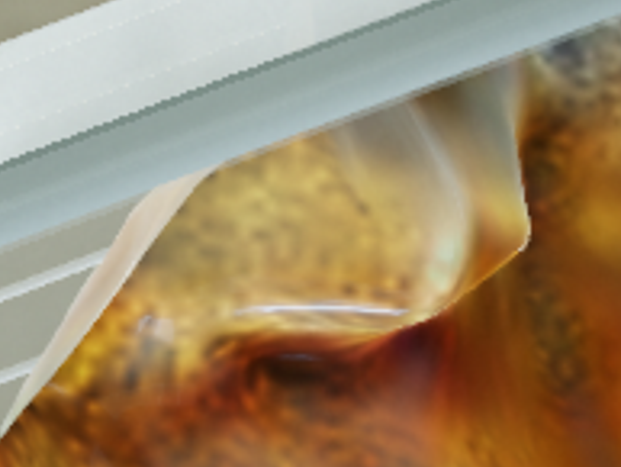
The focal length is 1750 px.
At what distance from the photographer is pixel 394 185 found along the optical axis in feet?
0.453

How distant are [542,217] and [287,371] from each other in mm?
42

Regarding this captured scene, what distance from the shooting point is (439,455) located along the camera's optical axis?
14.4cm

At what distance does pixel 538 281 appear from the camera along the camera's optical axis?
0.172m

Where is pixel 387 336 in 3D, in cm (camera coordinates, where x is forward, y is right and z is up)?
(14.5, 0.6, -0.8)

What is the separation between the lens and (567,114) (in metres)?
0.175

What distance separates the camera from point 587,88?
6.87 inches

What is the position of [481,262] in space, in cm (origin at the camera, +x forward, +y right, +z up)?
(13.8, 1.3, -0.2)

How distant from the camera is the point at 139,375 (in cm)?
13.8

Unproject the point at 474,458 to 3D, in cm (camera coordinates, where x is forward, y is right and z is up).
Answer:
(14.8, 1.4, -1.9)

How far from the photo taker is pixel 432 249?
13.3 cm

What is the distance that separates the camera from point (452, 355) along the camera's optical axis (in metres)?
0.153

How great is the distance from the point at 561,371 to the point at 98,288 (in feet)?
0.150

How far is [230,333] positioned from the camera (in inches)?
5.40
